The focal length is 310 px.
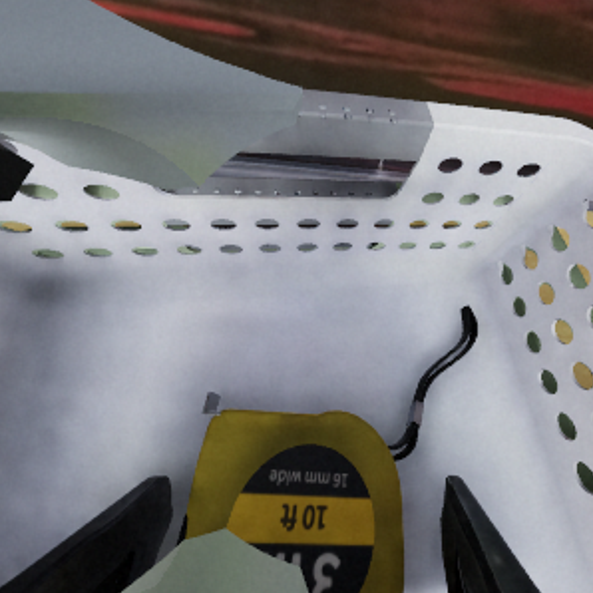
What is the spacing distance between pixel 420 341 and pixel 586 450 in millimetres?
65

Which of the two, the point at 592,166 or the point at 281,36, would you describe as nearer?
the point at 592,166

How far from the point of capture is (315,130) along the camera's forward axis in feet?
0.244

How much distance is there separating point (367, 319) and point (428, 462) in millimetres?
57

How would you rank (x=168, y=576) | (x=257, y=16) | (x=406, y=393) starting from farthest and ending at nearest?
(x=257, y=16), (x=406, y=393), (x=168, y=576)

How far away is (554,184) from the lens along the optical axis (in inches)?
3.27

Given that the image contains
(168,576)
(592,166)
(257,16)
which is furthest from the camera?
(257,16)

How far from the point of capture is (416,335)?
133 millimetres

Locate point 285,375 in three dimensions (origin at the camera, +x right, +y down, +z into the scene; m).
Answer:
(0.000, 0.028, 0.131)

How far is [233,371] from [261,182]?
7.2 cm

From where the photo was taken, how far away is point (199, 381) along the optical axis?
132 mm

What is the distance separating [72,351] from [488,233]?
0.168 m

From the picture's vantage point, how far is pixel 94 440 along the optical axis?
12.8 cm

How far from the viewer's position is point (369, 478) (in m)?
0.099

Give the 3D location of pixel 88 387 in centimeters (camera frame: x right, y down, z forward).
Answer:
(-6.5, 2.7, 13.4)

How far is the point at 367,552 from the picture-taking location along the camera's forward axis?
9.4 cm

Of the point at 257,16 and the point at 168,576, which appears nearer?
the point at 168,576

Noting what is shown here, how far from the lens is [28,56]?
1.6 cm

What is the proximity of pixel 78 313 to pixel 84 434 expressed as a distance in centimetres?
4.3

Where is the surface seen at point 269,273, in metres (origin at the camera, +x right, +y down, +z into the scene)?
(-0.007, -0.013, 0.142)

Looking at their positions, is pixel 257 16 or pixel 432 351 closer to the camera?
pixel 432 351

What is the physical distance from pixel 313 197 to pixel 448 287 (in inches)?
3.41

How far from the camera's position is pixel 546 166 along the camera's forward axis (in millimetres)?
80
